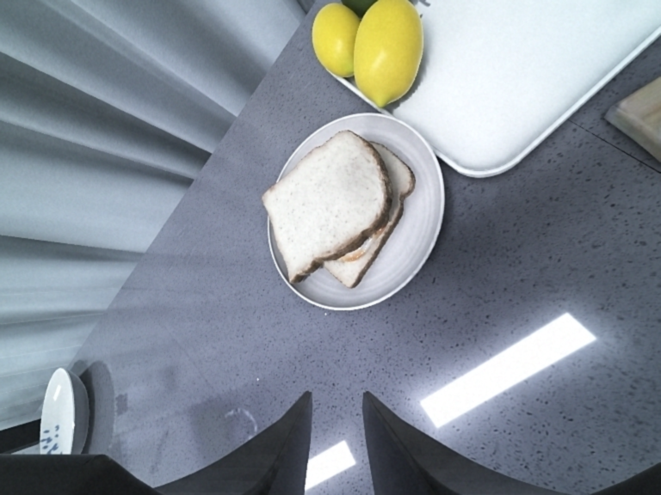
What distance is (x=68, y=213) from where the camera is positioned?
410 millimetres

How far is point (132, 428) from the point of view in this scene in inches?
18.80

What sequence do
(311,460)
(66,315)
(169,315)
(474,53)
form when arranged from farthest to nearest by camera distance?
1. (66,315)
2. (169,315)
3. (311,460)
4. (474,53)

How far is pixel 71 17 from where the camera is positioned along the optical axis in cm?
28.5

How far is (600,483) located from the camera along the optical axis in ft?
0.523

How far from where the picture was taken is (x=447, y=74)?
9.31 inches

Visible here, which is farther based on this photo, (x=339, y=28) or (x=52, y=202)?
(x=52, y=202)

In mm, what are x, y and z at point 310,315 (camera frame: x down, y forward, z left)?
(78, 292, 23)

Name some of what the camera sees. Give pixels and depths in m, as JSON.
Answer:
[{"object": "dish", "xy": [57, 438], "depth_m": 0.650}, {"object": "bread slice", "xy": [317, 192], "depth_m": 0.245}, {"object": "yellow lemon", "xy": [379, 32], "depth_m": 0.211}]

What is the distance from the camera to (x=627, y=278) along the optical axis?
0.163 meters

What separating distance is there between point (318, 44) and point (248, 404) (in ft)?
1.393

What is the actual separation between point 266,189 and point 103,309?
578mm

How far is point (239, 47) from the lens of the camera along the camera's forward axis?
0.382 meters

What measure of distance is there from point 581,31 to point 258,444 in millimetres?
313

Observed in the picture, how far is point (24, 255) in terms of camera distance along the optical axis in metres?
0.442

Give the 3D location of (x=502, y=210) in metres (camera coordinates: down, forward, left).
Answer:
(-0.030, 0.205, -0.137)

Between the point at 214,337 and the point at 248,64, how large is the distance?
0.423m

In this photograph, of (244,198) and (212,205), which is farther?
(212,205)
